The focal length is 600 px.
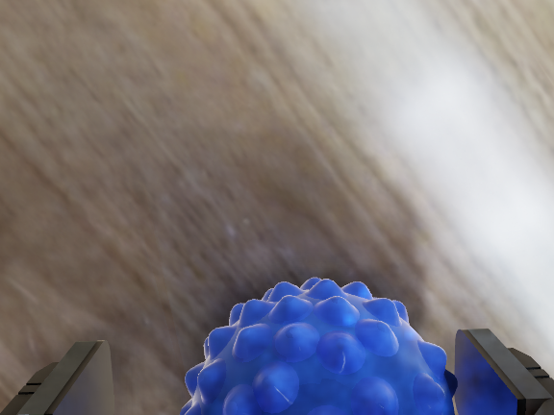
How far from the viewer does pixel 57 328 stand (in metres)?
0.167

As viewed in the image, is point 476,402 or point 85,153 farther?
point 85,153

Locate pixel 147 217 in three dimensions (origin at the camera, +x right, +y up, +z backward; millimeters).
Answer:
(-35, -3, -162)

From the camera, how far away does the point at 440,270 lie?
165 mm

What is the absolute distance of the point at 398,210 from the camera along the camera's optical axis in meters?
0.162

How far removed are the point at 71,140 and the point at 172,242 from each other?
3.8 centimetres

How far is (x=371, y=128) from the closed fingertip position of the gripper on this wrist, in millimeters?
65

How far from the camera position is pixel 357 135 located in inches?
6.22

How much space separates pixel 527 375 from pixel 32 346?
0.422ft

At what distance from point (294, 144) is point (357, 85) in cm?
2.2

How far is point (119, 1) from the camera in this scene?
0.152 metres

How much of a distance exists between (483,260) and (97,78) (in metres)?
0.114

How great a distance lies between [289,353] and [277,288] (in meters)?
0.023

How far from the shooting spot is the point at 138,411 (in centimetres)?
17.2

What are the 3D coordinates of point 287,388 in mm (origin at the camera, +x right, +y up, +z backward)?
(2, -34, -111)

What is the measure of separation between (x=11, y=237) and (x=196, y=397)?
7.2 centimetres

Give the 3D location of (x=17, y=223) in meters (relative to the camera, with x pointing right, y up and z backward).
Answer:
(-0.070, -0.004, -0.162)

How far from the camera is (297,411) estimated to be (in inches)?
4.33

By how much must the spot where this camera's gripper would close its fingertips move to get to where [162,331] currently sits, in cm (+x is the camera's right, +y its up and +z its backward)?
(-3.4, 0.4, -1.5)

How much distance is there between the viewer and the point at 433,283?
165 mm

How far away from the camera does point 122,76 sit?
155mm

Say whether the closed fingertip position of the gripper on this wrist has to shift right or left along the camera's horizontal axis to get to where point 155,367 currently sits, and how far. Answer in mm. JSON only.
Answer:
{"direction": "left", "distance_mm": 36}
